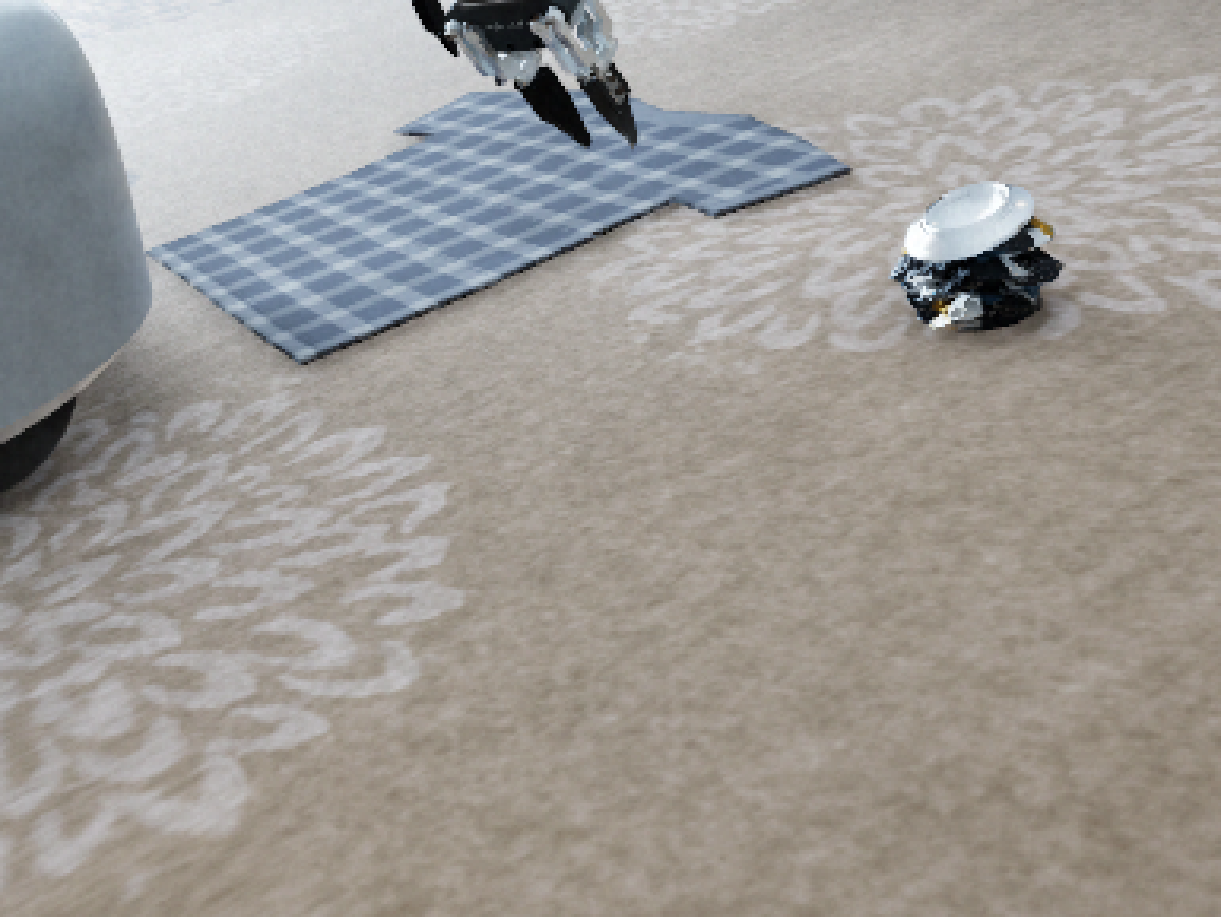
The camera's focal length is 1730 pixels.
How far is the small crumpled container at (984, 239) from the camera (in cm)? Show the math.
True span ~ 7.3 cm
Edges: (913, 306), (1040, 219)
Apparent span = sqrt((1040 - 913)**2 + (306 - 219)**2) = 154 px
Depth = focal length * true span / apparent span = 1730 * 7.3 / 154 = 82.0 cm
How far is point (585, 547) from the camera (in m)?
0.73
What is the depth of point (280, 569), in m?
0.78
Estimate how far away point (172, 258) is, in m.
1.25
